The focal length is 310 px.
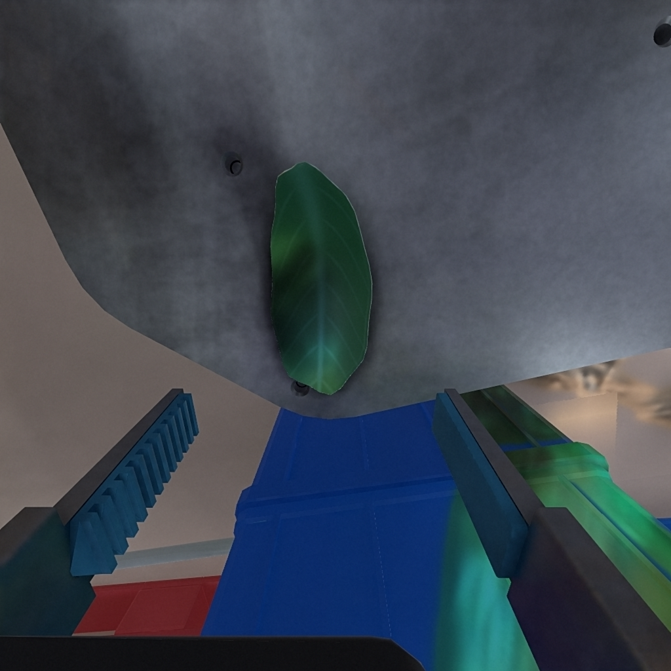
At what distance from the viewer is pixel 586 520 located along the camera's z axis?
10.58 inches

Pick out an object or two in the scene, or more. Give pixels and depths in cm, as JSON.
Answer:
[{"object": "green leaf", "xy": [306, 274], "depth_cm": 17.9}]

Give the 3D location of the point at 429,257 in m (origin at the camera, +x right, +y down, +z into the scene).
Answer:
(0.056, -0.046, 0.184)

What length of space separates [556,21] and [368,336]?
0.184 metres

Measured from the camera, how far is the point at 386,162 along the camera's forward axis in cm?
17.1

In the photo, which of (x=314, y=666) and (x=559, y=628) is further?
(x=559, y=628)

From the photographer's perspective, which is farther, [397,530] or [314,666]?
[397,530]

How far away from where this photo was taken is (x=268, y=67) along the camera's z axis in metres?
0.160

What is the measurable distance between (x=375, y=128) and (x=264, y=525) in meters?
0.358

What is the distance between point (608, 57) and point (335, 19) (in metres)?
0.138

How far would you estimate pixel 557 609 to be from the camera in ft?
0.170

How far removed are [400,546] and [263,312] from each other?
9.46 inches

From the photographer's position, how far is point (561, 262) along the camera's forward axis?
183mm

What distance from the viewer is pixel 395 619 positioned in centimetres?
22.3

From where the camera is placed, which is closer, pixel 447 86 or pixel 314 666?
pixel 314 666

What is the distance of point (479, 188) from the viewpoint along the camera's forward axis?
0.568 feet

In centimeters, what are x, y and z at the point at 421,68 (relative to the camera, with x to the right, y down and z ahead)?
(4.4, -13.7, 15.9)

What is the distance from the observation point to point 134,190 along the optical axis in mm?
177
